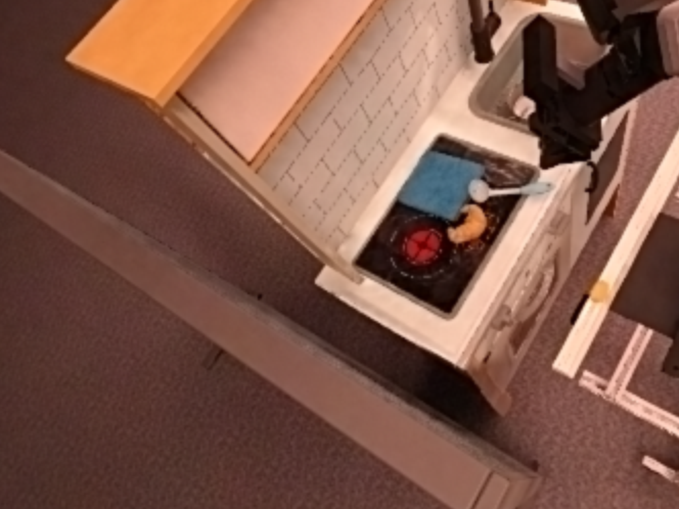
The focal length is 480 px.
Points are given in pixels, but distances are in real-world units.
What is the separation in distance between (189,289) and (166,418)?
1177 mm

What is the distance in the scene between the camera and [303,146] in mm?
650

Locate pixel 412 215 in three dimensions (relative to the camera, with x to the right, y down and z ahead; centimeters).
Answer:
(13.0, -5.9, 75.4)

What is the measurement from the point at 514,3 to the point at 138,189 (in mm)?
1640

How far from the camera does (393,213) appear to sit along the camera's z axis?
0.77m

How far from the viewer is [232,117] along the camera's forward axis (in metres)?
0.48

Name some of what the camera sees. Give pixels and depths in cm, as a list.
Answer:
- toy oven door (547, 276): 76.4 cm
- blue cloth (442, 187): 74.3 cm

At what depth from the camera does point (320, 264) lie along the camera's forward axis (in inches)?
62.50

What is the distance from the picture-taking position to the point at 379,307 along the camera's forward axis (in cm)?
71.5

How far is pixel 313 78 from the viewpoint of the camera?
53.6 centimetres

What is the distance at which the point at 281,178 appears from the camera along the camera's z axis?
2.114 feet

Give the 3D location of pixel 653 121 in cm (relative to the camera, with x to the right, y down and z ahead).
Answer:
(97.0, -40.7, 129.3)

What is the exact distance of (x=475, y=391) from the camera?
120.0 centimetres
